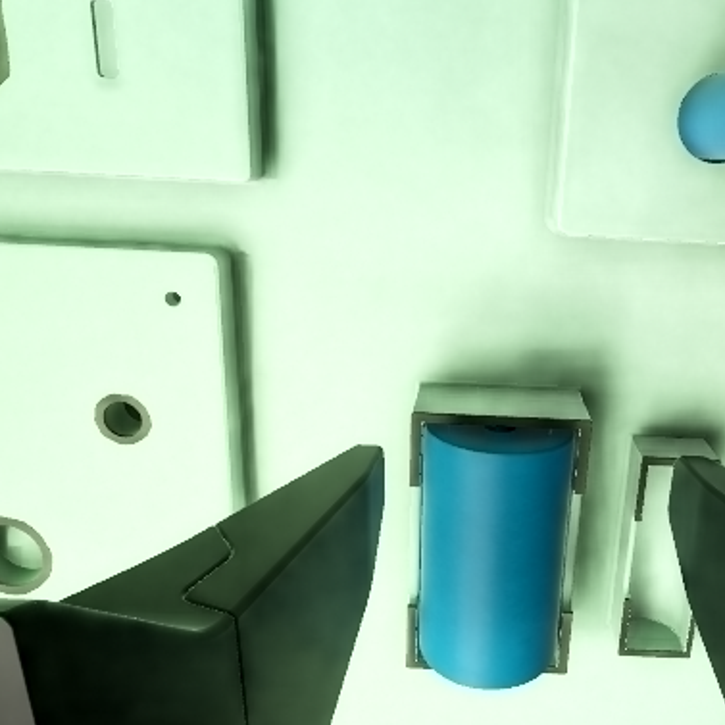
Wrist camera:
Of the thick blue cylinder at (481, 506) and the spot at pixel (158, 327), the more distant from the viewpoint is the spot at pixel (158, 327).
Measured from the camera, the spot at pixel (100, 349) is 6.8 in away.
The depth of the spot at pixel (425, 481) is 6.1 in.
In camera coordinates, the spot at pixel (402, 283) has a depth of 6.5 in.
